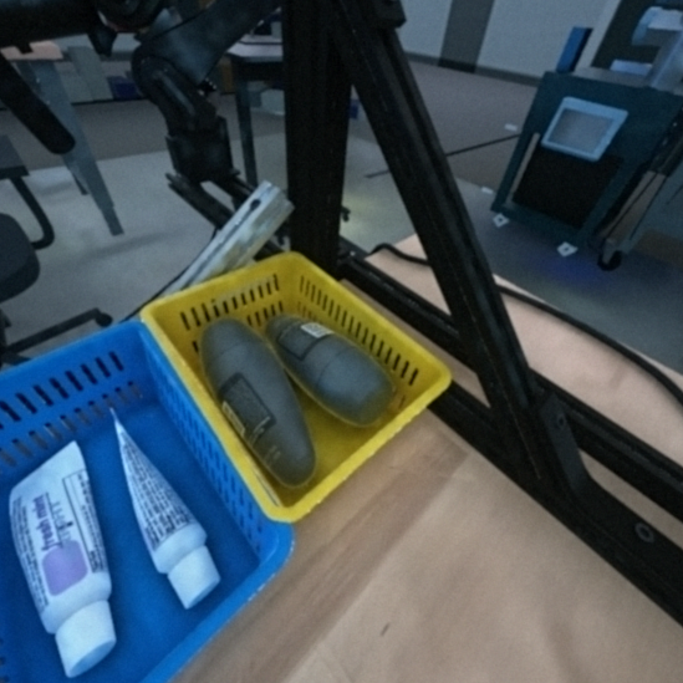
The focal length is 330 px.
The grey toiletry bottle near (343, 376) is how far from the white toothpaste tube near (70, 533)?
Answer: 146 mm
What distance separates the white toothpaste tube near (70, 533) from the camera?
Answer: 159 mm
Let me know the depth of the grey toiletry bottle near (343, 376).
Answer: 190 mm
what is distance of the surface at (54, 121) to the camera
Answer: 340 mm
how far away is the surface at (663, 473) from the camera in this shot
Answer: 194 mm
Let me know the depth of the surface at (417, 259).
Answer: 349 mm
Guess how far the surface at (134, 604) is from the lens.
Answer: 156 mm
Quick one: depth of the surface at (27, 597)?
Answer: 155 mm
